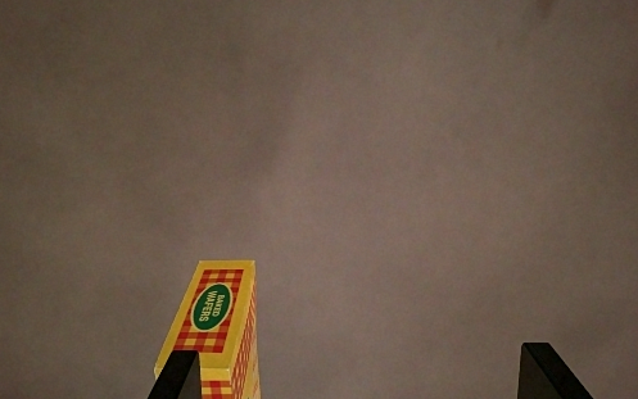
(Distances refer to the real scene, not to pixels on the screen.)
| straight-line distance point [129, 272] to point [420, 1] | 15.5 inches |
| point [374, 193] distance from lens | 22.2 inches |
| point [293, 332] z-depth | 25.7 inches |
